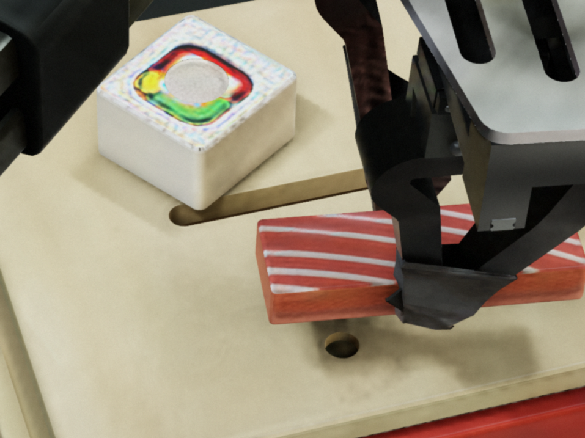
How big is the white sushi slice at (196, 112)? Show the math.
Physical span ≈ 4.5 cm
Edges: (119, 67), (270, 155)
Span in pixels = √((270 − 119)² + (155 − 67)²) = 175 px
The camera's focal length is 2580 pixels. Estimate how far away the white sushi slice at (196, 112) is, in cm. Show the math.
Distance = focal length × physical span ÷ span in pixels = 2580 × 4.5 ÷ 175 = 66.3 cm
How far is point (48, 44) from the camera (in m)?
0.316
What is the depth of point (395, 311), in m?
0.595
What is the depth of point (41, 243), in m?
0.645
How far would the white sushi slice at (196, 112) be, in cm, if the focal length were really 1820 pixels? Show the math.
Distance = focal length × physical span ÷ span in pixels = 1820 × 4.5 ÷ 175 = 46.8 cm
